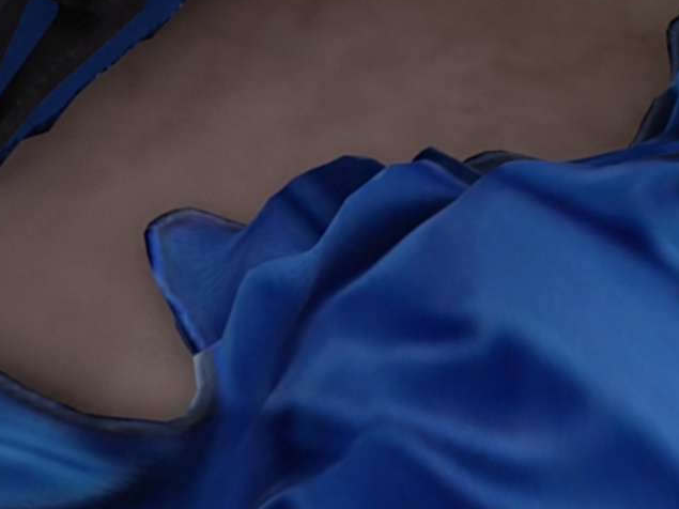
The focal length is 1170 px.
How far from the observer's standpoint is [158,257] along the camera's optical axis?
1.162ft

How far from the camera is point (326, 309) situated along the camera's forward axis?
267mm

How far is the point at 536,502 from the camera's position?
0.664ft

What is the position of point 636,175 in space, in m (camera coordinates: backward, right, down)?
(-0.226, 0.058, -0.015)

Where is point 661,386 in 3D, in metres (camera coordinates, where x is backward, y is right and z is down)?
(-0.190, 0.053, 0.022)

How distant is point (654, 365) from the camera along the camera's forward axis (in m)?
0.19

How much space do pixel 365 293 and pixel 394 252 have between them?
0.042ft

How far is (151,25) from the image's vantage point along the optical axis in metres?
0.46

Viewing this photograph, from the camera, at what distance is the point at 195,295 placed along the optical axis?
0.34 meters

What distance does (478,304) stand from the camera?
0.23 metres

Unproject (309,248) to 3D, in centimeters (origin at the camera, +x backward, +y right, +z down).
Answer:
(-33.5, -0.8, -0.2)

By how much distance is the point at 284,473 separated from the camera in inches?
9.63

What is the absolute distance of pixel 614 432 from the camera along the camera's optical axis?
19.5cm
